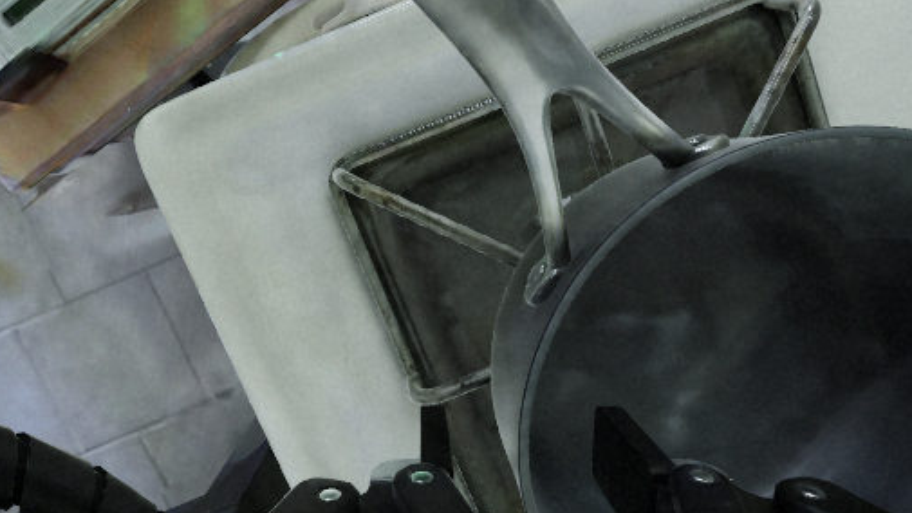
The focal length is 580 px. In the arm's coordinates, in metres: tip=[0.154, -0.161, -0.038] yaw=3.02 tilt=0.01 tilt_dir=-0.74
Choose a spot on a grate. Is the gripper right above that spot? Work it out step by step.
Grate: pixel (481, 380)
Going straight down, the gripper lands at: (490, 373)
Gap right in the picture ≈ -0.001 m
Gap up in the picture ≈ -0.011 m
Picture right, in the arm's axes = (cos(yaw), sin(yaw)) = (cos(3.02), sin(3.02)) = (-0.993, 0.121)
Picture up, in the arm's axes = (-sin(yaw), cos(yaw)) = (-0.121, -0.993)
Move = gap right × picture right + gap up × picture up = -0.001 × (-0.993, 0.121) + (-0.011) × (-0.121, -0.993) = (0.002, 0.011) m
Target = tip + move = (0.154, -0.161) + (0.002, 0.011) = (0.156, -0.150) m
Length of the move = √(0.002² + 0.011²) = 0.011 m
Lined up (within 0.02 m)? 0.011 < 0.02, so yes
